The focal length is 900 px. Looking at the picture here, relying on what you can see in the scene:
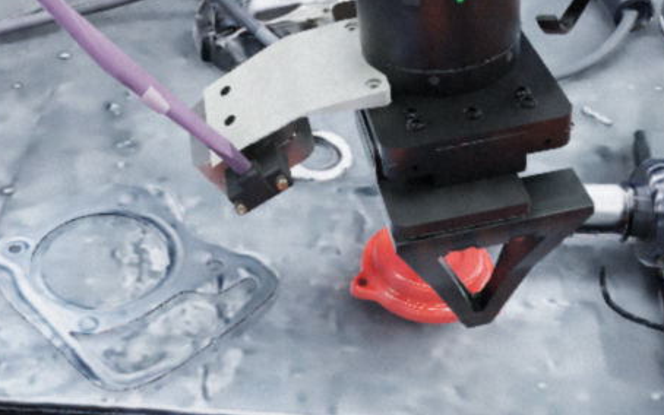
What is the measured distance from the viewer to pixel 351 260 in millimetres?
428

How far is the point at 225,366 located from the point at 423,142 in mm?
142

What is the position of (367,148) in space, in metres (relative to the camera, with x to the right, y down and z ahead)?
(0.012, -0.021, 0.315)

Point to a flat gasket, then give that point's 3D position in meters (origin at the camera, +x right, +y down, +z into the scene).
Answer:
[139,200], at (-0.095, -0.003, 0.444)

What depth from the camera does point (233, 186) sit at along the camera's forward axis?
32.2cm

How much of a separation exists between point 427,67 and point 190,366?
162 millimetres

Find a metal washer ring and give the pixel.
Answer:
(302, 173)

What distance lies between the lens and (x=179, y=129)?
1.616 ft

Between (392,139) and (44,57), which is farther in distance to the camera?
(44,57)

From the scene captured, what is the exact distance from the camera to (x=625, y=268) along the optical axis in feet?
1.440

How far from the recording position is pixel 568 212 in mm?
300

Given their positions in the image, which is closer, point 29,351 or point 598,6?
point 29,351

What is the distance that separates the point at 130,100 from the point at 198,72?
47mm

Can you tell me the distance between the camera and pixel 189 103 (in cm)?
51.1

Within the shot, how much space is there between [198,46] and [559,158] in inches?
8.68

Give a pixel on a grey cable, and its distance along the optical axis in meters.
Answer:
(41,18), 0.545 meters

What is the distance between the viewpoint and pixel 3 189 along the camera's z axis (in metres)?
0.446

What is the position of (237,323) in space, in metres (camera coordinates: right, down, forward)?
(-0.041, 0.050, 0.391)

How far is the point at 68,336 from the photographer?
37.8cm

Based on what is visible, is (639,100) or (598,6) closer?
(639,100)
